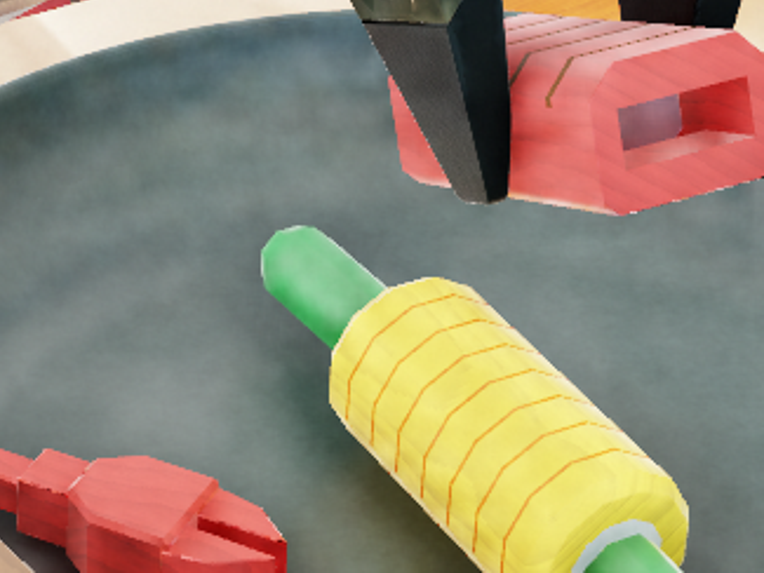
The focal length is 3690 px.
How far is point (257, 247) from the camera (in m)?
0.69
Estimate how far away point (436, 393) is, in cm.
60.1
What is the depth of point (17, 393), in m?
0.65
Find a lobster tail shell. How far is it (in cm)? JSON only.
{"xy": [555, 135], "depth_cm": 59.0}
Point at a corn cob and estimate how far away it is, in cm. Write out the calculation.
Location: (523, 508)
Endpoints: (436, 521), (572, 385)
Size in the image = √((572 - 436)² + (521 - 385)²) = 192 px
Physical size ≈ 3.1 cm
Distance from the camera = focal length · physical size / size in the image = 3690 · 3.1 / 192 = 59.6 cm
